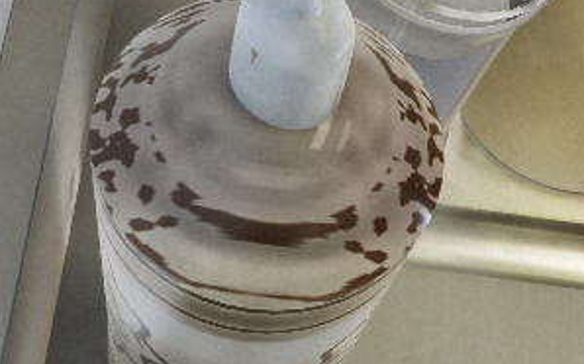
range to pixel (147, 318): 31 cm
the pump bottle @ (220, 353) depth (from camera): 30 cm
estimated depth of pixel (539, 359): 45 cm
viewer distance to pixel (486, 359): 45 cm
the pump bottle @ (220, 353) / pixel (416, 163) distance: 7 cm
measured depth of pixel (381, 202): 27 cm
measured depth of pixel (416, 163): 28 cm
pixel (298, 233) depth: 27 cm
